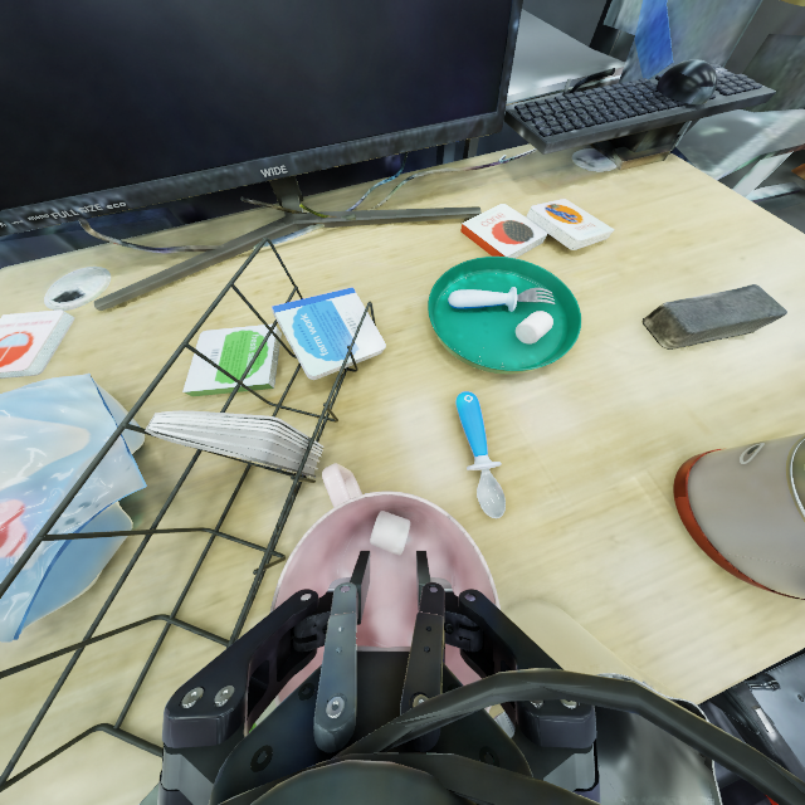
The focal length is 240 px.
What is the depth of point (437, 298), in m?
0.327
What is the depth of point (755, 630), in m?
0.187
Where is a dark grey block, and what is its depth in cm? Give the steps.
Position in the image: (721, 312)
Endpoints: (709, 294), (719, 339)
Apparent size = √((719 - 709)² + (339 - 294)²) = 46 px
Real size ≈ 5.5 cm
Depth = focal length × real size / apparent size = 240 × 5.5 / 46 = 28.7 cm
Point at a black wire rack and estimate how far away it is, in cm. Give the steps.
Position in the image: (54, 691)
Endpoints: (79, 478), (256, 592)
Apparent size = √((256 - 79)² + (592 - 478)²) = 211 px
Real size ≈ 12.9 cm
Depth = focal length × real size / apparent size = 240 × 12.9 / 211 = 14.7 cm
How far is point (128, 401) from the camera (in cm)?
28.9
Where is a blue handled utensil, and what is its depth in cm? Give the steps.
Position in the image: (484, 493)
Endpoints: (470, 392), (492, 518)
Apparent size = √((492 - 470)² + (518 - 392)²) = 128 px
Real size ≈ 12.2 cm
Depth = focal length × real size / apparent size = 240 × 12.2 / 128 = 22.9 cm
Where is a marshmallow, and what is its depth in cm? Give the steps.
Position in the image: (388, 528)
Endpoints: (373, 527), (406, 538)
Apparent size = √((406 - 373)² + (538 - 527)²) = 35 px
Real size ≈ 2.8 cm
Depth = focal length × real size / apparent size = 240 × 2.8 / 35 = 19.2 cm
